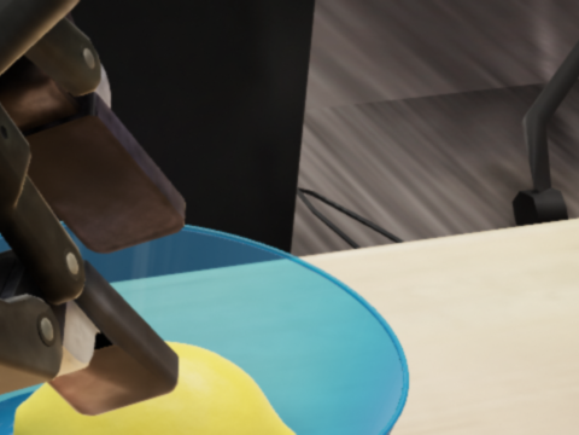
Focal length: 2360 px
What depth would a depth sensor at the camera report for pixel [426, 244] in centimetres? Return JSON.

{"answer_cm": 70.5}

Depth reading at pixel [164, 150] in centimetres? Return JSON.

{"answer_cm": 244.7}

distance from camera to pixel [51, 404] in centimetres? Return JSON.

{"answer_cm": 53.8}

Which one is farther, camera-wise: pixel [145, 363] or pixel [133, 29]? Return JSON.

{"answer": "pixel [133, 29]"}

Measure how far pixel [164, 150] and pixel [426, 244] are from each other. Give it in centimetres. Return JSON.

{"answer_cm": 175.2}

